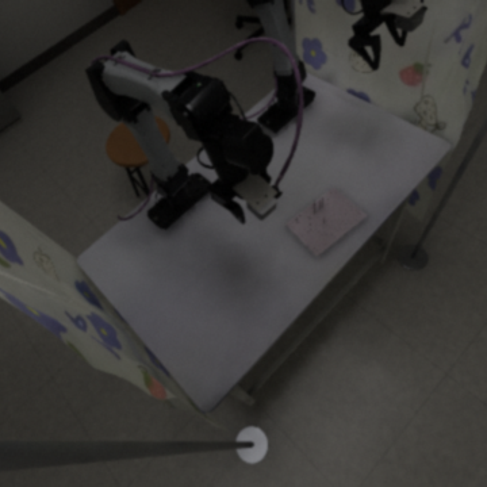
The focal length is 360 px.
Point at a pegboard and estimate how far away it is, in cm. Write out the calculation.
Pixel: (346, 215)
Edge pixels: (300, 241), (350, 201)
Size in pixels = sqrt((350 - 300)^2 + (241 - 201)^2) = 64 px
True size: about 17.8 cm
Distance from the camera = focal length * true size / size in pixels = 360 * 17.8 / 64 = 100.1 cm
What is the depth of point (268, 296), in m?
0.910
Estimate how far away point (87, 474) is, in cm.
146.5
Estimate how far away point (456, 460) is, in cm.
128.3
